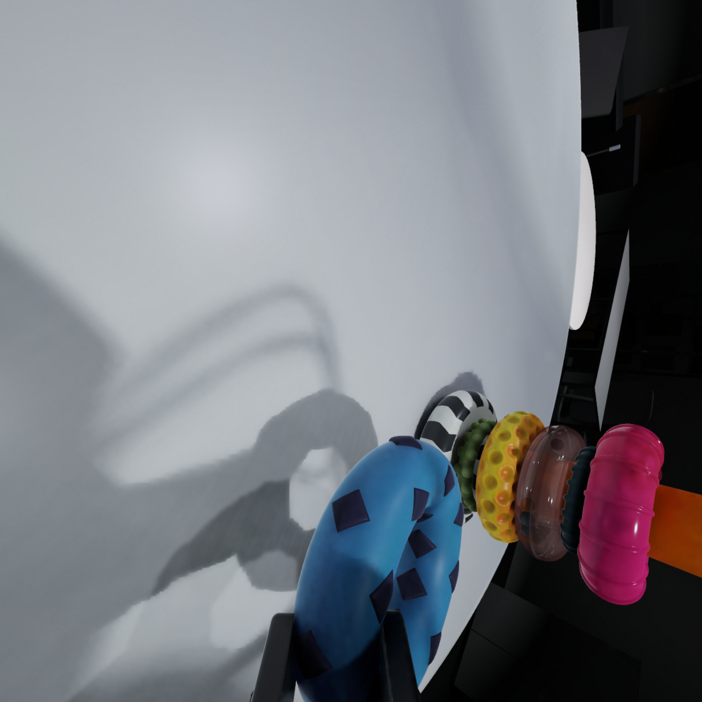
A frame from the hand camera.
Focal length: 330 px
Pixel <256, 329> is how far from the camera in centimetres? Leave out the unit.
14.1

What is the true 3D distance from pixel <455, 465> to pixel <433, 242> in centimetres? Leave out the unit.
15.8

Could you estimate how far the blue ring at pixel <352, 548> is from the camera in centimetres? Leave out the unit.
8.9

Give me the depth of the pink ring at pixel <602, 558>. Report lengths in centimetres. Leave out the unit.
15.8

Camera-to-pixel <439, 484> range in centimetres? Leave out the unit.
11.8

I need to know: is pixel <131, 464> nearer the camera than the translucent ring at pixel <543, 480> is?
Yes.

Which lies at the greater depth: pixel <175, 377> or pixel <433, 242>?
pixel <433, 242>

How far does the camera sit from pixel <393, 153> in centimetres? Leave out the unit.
20.4

